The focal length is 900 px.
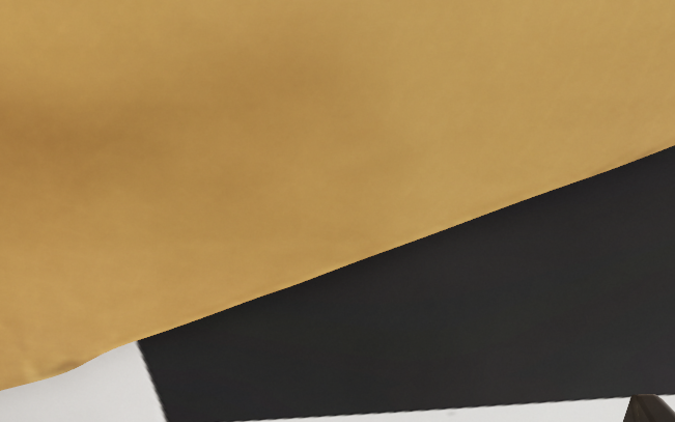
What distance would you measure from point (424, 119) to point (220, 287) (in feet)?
0.18

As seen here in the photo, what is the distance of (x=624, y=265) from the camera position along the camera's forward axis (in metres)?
0.18

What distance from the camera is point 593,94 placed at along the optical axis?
153mm

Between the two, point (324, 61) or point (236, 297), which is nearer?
point (324, 61)

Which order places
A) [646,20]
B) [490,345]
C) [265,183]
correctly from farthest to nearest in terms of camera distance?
[490,345], [265,183], [646,20]

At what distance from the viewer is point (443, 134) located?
0.16m

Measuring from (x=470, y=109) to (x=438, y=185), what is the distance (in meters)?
0.02

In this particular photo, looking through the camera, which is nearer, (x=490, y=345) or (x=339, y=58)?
(x=339, y=58)

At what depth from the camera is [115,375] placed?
0.21 meters

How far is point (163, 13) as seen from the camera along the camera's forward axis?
5.67 inches

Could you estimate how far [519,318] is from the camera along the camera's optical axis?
0.639 ft

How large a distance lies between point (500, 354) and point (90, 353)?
0.09 meters

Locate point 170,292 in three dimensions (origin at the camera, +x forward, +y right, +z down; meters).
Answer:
(0.184, -0.034, 0.017)

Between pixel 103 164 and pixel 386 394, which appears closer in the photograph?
pixel 103 164

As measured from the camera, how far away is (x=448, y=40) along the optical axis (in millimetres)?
146

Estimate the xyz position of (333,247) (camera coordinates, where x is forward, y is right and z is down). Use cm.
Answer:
(17.6, -0.1, 0.7)

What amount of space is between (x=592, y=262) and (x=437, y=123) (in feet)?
0.17

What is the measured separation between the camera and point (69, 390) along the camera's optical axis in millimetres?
212

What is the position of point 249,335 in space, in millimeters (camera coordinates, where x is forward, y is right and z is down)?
(199, -19, 27)

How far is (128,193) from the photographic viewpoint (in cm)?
16.7

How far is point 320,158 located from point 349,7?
0.098 feet

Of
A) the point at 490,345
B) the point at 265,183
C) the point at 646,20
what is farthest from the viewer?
the point at 490,345

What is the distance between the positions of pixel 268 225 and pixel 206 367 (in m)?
0.05
